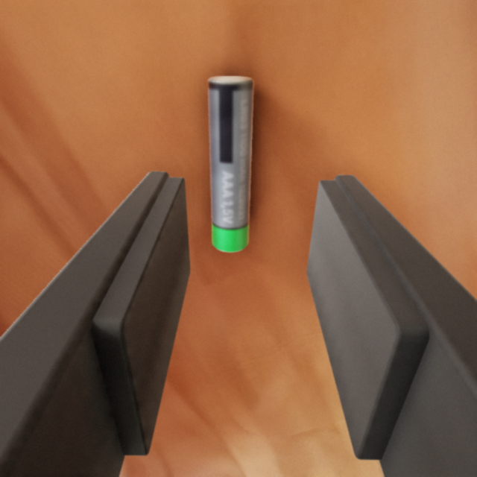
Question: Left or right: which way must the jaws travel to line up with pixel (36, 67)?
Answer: Going by the photo, left.

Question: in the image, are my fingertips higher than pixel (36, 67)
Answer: No.

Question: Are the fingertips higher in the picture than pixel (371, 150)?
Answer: No.

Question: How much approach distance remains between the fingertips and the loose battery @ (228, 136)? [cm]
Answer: Something like 1.6 centimetres.

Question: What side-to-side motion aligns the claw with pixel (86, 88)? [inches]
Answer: It comes to 1.5 inches left.

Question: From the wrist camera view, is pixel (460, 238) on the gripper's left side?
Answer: no

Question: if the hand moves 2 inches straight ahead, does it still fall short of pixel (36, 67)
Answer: no

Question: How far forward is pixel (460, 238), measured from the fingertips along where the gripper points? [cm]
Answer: 2.7 centimetres.

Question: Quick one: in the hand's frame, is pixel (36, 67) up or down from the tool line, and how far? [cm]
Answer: You'd move 2.9 centimetres up.

